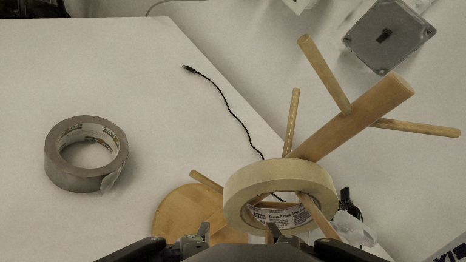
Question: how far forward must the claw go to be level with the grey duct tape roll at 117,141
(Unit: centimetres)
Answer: Looks like 18.8cm.

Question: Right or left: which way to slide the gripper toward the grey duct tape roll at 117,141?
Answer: Pretty sure it's left.

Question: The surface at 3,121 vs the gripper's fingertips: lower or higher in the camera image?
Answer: The surface at 3,121 is higher in the camera image.

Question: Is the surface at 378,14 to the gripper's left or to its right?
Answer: Confirmed: right.

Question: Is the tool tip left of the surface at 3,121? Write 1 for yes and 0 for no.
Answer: 0

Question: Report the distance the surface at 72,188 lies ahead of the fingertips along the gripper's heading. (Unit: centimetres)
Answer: Estimated 15.5cm.

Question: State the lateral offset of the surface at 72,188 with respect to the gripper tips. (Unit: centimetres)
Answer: My estimate is 22.0cm to the left.

